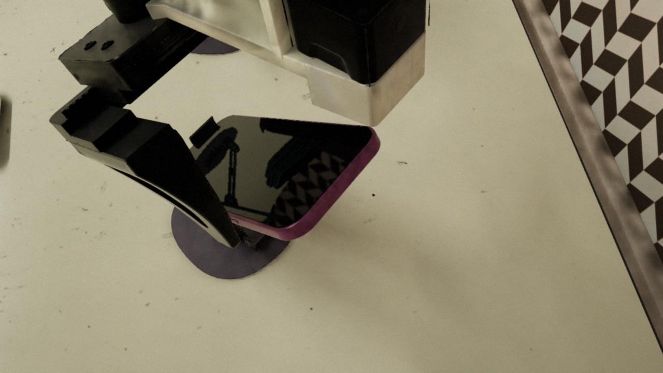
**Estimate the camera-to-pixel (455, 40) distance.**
Approximately 50.7 cm

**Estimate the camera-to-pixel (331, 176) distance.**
Approximately 27.4 cm

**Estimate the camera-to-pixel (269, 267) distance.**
Approximately 41.1 cm

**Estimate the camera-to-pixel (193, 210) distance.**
Approximately 24.2 cm

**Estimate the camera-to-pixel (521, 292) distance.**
Approximately 40.9 cm

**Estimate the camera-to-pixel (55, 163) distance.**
Approximately 44.2 cm

